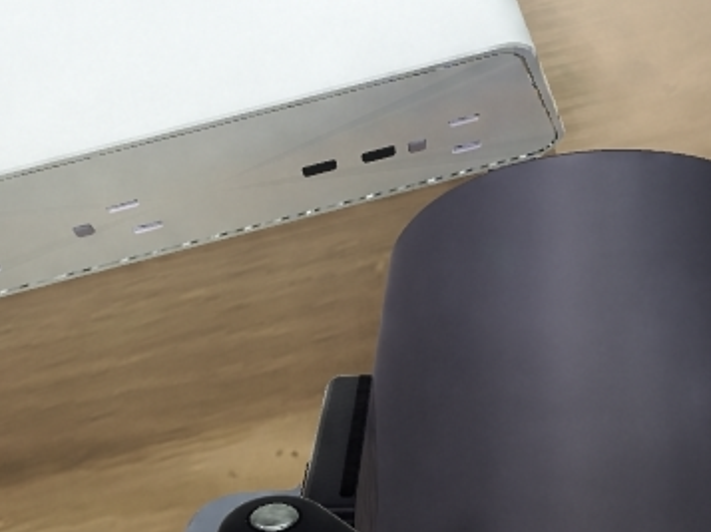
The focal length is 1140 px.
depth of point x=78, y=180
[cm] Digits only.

25.2

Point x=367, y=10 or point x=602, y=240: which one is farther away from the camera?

point x=367, y=10

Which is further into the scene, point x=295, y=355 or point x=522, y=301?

point x=295, y=355

